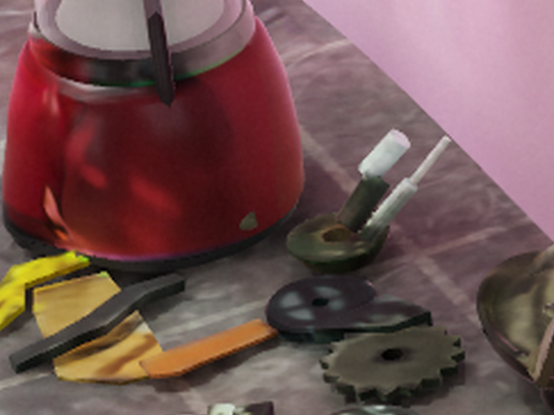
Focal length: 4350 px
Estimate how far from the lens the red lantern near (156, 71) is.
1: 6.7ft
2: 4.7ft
1

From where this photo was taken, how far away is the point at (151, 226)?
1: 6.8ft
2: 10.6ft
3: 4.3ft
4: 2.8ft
1

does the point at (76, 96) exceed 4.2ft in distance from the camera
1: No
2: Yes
2

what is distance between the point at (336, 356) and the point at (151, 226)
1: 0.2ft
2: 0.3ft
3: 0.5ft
3

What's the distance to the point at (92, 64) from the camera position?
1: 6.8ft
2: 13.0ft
1

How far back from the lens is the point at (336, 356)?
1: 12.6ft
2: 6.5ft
2

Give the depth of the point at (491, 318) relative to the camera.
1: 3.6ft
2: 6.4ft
2

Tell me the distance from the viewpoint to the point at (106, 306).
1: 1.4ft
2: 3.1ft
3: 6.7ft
3

